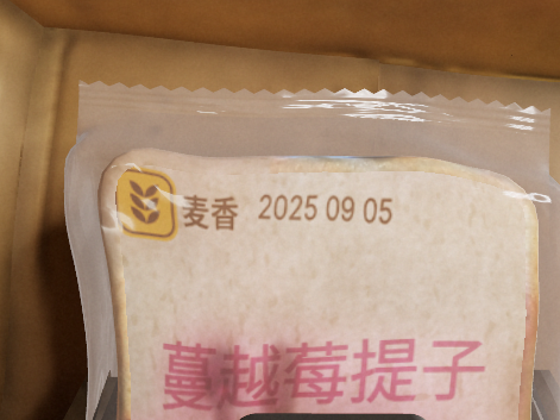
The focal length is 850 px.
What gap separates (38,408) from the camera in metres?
0.193

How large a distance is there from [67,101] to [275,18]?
2.09 inches

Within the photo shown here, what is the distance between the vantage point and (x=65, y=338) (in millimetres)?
193

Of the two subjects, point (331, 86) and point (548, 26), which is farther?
point (331, 86)

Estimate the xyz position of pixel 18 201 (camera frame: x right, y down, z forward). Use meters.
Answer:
(-0.059, -0.002, 0.194)

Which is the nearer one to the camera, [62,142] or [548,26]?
[548,26]

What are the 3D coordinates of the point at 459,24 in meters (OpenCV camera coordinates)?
(0.036, -0.037, 0.168)

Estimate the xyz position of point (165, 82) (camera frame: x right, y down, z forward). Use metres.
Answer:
(-0.026, -0.029, 0.195)

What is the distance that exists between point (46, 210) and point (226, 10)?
2.43 inches

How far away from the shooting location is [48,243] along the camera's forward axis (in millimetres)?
193

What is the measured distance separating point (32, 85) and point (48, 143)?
0.014 metres

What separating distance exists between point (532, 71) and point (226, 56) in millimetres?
69

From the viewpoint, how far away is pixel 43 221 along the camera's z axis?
193 millimetres

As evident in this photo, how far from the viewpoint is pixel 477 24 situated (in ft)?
0.550

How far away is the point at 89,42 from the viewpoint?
19.5 cm

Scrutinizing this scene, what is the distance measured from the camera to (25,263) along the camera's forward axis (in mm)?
194

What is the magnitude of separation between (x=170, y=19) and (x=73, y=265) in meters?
0.059

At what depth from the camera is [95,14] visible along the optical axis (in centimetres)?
18.3

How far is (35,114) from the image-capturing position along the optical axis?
0.194 m
